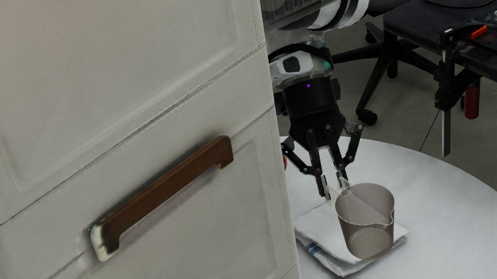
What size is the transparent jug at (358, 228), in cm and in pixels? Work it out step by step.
Actual span: about 10.5 cm
Edges: (357, 257), (361, 182)
Apparent span = sqrt((361 - 357)^2 + (257 - 182)^2) = 75 px
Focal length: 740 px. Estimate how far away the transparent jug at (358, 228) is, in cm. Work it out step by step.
Depth = focal length * actual span / apparent span = 740 * 10.5 / 75 = 103.6 cm
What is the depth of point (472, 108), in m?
1.391
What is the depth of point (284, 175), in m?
0.717
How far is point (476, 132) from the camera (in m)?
2.670
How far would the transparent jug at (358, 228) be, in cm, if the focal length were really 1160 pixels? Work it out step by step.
Depth = focal length * actual span / apparent span = 1160 * 10.5 / 75 = 162.4 cm
